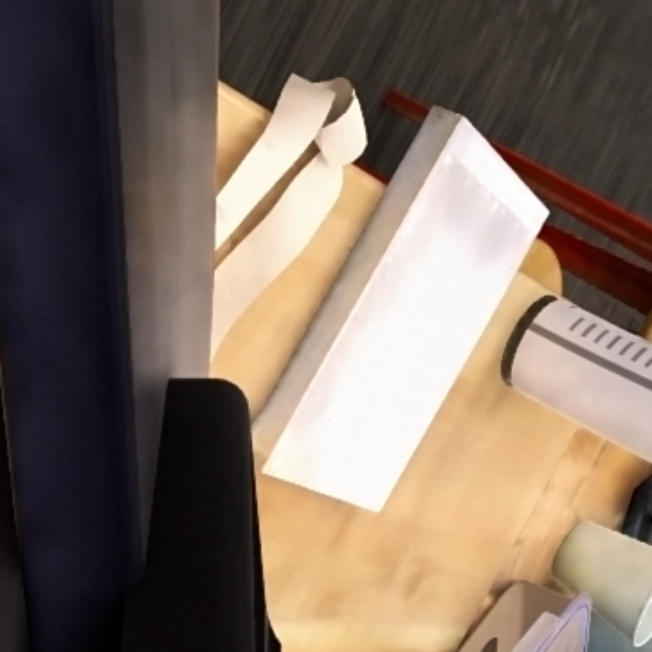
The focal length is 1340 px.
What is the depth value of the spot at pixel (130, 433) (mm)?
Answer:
I'd estimate 62 mm.
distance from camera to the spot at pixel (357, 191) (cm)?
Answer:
I'd estimate 69 cm.
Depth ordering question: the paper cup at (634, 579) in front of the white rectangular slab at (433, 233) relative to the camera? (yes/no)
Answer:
No
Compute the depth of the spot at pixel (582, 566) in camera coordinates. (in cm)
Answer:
The spot at pixel (582, 566) sits about 116 cm away.
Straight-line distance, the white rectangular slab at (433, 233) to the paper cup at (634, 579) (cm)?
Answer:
They're about 51 cm apart.
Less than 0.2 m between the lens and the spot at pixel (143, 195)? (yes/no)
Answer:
Yes
